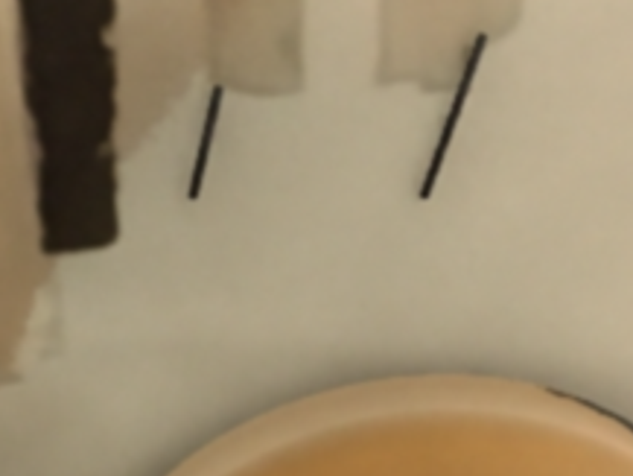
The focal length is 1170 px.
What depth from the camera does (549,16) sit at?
0.19m

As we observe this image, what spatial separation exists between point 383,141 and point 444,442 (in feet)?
0.17

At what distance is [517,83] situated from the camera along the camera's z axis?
0.646ft

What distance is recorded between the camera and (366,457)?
0.20 meters

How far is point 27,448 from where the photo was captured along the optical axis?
0.710 feet

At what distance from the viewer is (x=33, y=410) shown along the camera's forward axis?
0.21m

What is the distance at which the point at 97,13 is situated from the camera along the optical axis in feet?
0.58

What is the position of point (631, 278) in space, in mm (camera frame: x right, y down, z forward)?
(55, 7, 220)

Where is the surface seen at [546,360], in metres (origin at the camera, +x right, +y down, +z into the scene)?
(0.041, 0.023, 0.227)

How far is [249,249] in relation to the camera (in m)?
0.20

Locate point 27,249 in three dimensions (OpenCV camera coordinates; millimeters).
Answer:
(-49, 2, 196)

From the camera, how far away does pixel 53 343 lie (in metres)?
0.21

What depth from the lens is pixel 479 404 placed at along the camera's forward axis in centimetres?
21.5
